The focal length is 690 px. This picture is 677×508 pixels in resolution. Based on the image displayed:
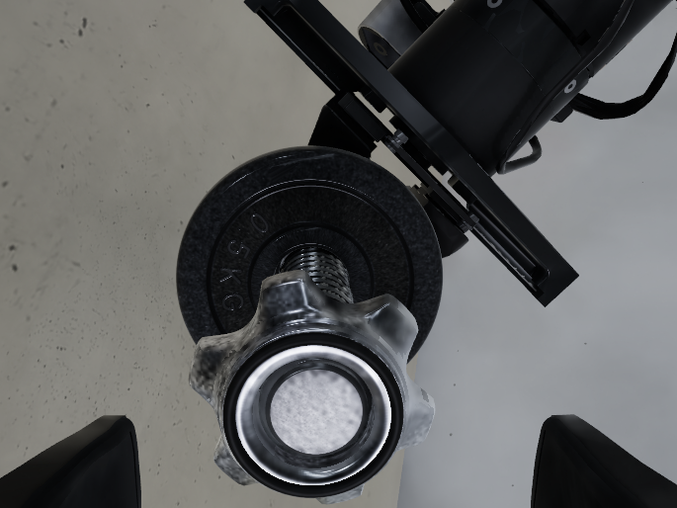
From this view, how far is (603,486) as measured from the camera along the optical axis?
0.089 meters

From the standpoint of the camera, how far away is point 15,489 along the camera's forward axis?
0.289 feet

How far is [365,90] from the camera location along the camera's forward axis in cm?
25.8

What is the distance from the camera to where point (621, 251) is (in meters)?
0.702

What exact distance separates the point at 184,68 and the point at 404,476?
439 millimetres

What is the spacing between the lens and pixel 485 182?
0.815 feet

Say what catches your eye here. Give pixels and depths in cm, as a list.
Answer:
- silver star nut (338, 334): 13.9 cm

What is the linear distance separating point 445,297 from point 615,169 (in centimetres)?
23.4

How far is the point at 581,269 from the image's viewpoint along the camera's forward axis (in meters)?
0.712

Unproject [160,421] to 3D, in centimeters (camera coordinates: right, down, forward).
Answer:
(-10.7, 10.1, 41.8)

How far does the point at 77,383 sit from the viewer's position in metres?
0.370

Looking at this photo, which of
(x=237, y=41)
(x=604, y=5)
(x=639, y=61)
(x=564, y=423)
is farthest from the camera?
(x=639, y=61)

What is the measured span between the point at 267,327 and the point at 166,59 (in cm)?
35.9

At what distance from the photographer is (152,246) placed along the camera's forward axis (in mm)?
428

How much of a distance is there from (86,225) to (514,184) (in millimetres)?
553

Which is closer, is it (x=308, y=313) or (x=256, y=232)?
(x=308, y=313)

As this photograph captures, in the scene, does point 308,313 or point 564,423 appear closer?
point 564,423

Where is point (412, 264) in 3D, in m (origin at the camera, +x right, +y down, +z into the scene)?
(0.025, 0.004, 0.237)
